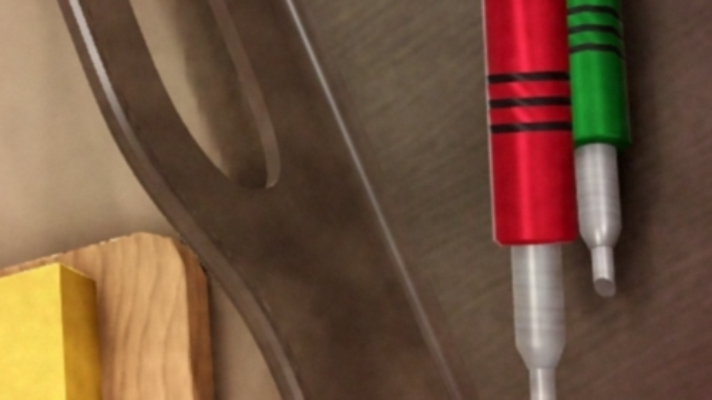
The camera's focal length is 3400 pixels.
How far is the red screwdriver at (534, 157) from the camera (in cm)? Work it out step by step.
Real size ≈ 1.3 cm
Edge pixels: (489, 160), (573, 155)
Apparent size = sqrt((573 - 489)^2 + (160 - 155)^2) = 84 px
Depth = focal length * real size / apparent size = 3400 * 1.3 / 84 = 52.6 cm
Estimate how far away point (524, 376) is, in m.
0.651
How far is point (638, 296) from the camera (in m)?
0.644
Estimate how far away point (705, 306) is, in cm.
63.7
